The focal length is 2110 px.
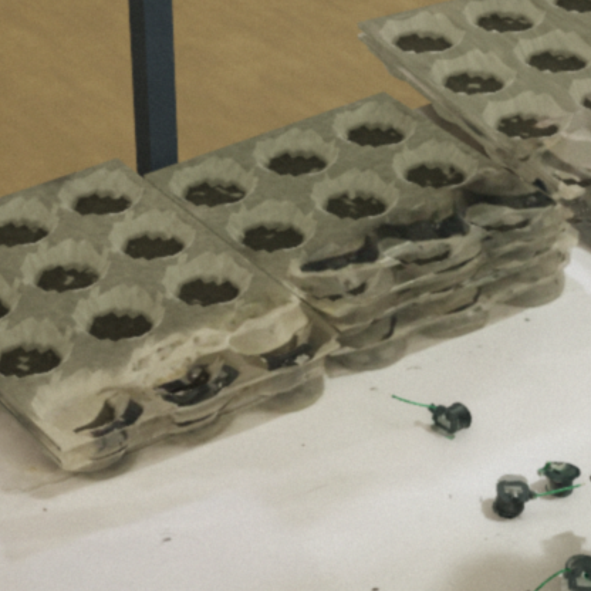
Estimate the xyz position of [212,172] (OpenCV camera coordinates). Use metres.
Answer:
(-0.106, -0.157, 2.700)

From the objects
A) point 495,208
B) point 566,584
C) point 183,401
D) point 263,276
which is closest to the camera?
point 566,584

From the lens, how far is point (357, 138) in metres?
2.796

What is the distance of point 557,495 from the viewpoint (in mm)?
2228

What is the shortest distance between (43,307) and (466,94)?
0.737 metres

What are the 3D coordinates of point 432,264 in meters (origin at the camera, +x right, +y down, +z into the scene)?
(0.162, -0.036, 2.494)

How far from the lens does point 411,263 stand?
2.498 metres

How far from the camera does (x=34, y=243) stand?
253.8 cm

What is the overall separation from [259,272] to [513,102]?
558mm

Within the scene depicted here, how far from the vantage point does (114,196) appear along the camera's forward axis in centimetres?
266.7

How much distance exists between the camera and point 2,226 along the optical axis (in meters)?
2.612

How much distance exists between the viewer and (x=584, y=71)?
9.549 feet

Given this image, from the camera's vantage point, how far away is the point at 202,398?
230.3 cm

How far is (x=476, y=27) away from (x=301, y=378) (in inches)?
32.64

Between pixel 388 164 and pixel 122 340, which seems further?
pixel 388 164

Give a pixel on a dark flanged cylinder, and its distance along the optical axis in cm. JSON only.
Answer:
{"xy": [456, 418], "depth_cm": 230.2}

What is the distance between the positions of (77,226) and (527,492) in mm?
690

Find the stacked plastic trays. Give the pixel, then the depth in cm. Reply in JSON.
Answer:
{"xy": [95, 314], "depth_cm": 244.4}

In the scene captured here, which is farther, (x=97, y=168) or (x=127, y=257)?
(x=97, y=168)
